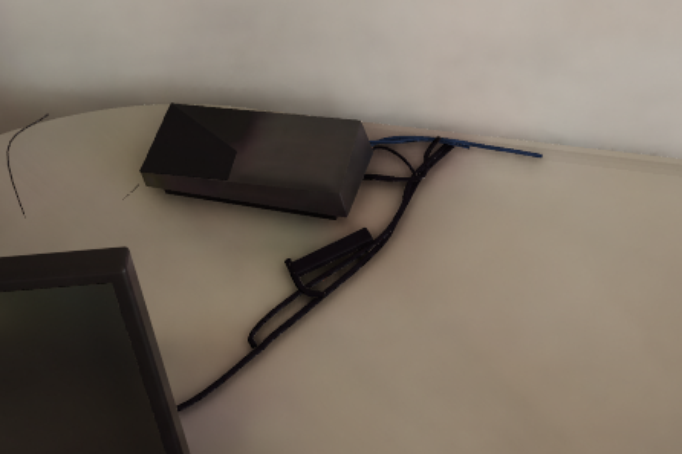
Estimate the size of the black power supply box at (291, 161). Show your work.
Physical size ~ 27.1 cm
Edge pixels: (154, 140), (365, 173)
Size in pixels = sqrt((365 - 154)**2 + (173 - 140)**2) = 214 px
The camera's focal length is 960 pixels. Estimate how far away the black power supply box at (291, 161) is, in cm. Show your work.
Depth = focal length * physical size / size in pixels = 960 * 27.1 / 214 = 121.6 cm
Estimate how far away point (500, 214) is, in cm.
114.1
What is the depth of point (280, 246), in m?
1.143
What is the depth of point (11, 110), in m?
1.456
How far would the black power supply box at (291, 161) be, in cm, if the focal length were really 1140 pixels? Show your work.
Depth = focal length * physical size / size in pixels = 1140 * 27.1 / 214 = 144.4 cm
